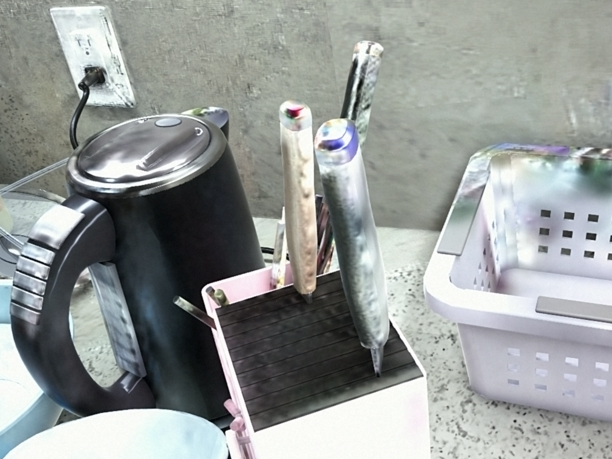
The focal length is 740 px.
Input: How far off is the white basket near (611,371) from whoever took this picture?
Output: 546 mm
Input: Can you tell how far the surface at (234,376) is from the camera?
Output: 371 mm
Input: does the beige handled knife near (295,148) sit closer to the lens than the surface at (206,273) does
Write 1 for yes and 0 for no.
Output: 1
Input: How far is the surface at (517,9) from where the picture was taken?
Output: 650 mm
